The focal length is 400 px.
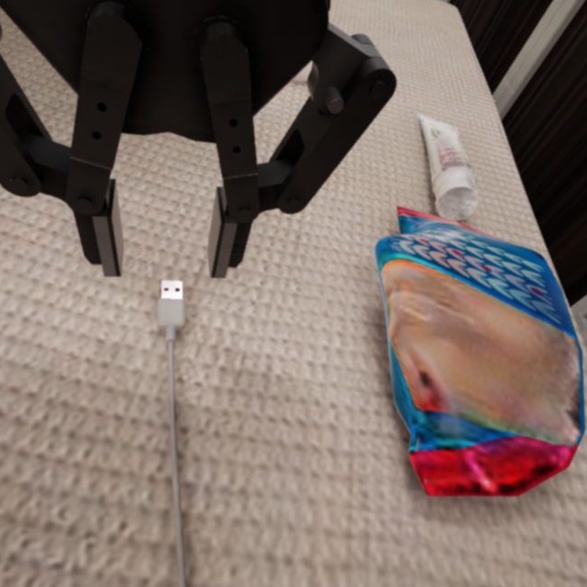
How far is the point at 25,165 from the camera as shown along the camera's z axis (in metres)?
0.12

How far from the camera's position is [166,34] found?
101 mm

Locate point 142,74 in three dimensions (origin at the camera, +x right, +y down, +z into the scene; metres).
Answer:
(-0.041, -0.060, 0.107)

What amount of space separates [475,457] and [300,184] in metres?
0.14

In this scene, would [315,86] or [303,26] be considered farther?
[315,86]

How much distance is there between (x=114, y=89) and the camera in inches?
4.05

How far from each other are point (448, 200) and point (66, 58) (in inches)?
11.03

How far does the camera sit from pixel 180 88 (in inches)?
4.42

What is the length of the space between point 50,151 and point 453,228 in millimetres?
227

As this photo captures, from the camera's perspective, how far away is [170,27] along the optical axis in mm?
100

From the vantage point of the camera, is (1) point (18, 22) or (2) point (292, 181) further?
(2) point (292, 181)

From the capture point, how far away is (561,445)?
0.630ft

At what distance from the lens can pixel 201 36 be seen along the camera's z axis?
0.336 ft

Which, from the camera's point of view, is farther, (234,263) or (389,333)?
(389,333)

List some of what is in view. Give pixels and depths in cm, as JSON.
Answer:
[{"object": "usb plug", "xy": [169, 315], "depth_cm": 20.5}, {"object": "white toothpaste tube", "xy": [439, 142], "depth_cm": 37.6}]

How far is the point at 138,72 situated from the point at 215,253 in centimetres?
7.6

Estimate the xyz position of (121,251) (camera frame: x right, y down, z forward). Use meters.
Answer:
(-0.077, -0.019, 0.173)

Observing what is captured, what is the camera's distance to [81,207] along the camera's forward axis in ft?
0.44
